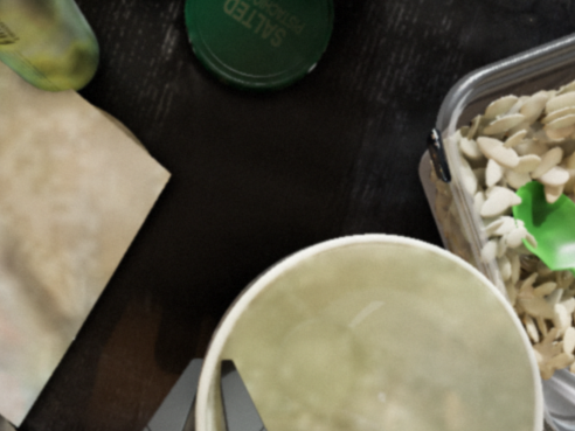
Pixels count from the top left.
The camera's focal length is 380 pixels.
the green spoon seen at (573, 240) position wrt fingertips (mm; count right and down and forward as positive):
+180, -18, +70
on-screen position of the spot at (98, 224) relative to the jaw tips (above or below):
above
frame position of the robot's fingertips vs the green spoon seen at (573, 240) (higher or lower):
lower
